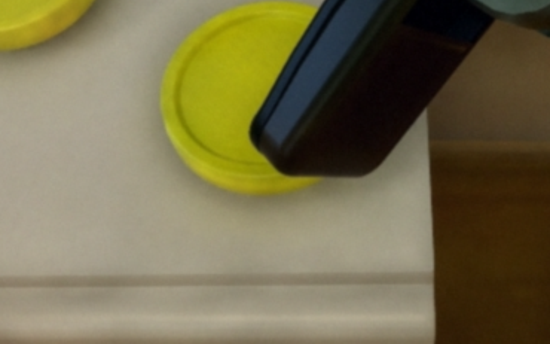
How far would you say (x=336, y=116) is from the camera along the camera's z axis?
0.10m

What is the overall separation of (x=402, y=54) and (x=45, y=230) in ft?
0.22

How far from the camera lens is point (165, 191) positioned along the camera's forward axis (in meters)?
0.14

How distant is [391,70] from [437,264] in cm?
71.6

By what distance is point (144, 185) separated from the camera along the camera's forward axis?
0.14 m

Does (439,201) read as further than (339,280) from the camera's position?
Yes

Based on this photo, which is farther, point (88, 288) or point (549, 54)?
point (549, 54)

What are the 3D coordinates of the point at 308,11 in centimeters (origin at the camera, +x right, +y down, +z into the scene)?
(0.5, -2.6, 15.1)

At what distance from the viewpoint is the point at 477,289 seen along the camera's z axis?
0.79 meters

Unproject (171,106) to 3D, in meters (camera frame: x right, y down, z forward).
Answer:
(-0.016, -0.010, 0.144)

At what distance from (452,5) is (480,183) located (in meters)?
0.74

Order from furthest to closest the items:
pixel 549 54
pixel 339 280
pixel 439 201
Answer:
pixel 439 201 > pixel 549 54 > pixel 339 280

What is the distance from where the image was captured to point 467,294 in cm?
78.5

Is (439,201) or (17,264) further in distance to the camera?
(439,201)

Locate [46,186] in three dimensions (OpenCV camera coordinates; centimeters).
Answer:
(-3.6, 0.2, 14.7)

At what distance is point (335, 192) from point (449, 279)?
673mm

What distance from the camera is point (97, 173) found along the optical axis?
14.7 cm

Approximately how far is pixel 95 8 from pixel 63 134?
0.03 meters

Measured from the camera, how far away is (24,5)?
0.525ft

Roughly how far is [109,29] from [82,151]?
0.03m

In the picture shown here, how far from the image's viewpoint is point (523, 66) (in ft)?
2.43

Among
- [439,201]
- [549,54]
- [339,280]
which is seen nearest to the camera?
[339,280]

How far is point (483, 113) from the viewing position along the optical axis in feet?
2.63
